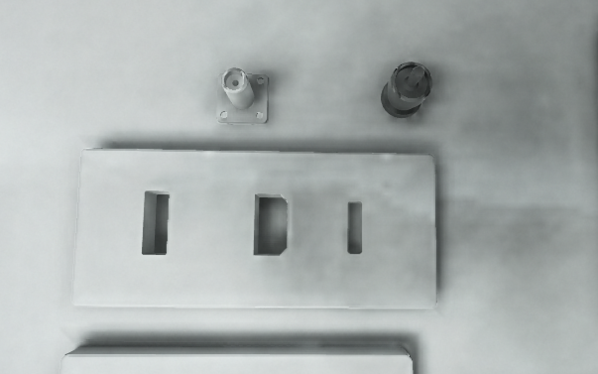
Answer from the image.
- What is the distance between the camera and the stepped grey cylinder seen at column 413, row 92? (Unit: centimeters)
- That's 12.2 centimeters.
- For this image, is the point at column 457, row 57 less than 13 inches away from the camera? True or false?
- True
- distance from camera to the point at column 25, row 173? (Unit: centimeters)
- Estimated at 13.5 centimeters.
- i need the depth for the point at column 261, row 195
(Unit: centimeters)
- It's 13.0 centimeters away.
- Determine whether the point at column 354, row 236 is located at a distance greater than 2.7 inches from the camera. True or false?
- True
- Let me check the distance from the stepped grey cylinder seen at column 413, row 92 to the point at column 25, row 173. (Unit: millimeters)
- About 134 millimeters.
